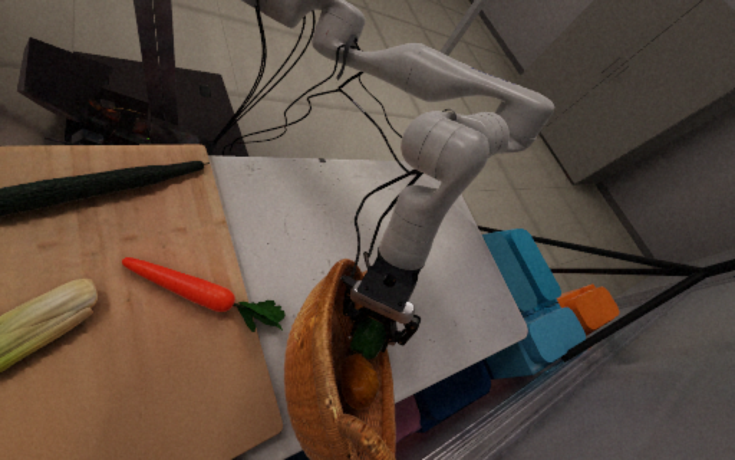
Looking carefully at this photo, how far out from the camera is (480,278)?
87.0 cm

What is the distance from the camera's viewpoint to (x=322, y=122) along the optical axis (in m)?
1.700

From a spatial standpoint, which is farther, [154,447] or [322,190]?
[322,190]

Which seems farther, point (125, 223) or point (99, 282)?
point (125, 223)

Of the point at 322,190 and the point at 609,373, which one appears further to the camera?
the point at 609,373

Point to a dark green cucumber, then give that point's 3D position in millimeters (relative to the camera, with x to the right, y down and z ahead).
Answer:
(16, 201), at (-504, -40, 440)

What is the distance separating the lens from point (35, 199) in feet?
1.482

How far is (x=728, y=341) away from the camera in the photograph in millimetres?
805

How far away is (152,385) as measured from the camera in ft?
1.442

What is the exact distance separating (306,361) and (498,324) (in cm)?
64.3

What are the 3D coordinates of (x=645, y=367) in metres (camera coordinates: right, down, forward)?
(0.769, 0.380, 0.848)

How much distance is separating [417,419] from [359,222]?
0.550 meters

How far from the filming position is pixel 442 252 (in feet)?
2.796

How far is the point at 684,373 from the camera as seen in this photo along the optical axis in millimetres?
732

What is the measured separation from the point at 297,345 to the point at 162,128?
955 mm

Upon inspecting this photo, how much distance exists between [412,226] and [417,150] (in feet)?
0.328

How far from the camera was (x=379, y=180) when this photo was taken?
2.866ft

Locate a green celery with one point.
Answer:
(78, 296)

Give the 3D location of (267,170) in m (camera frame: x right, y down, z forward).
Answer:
(-0.235, -0.140, 0.721)
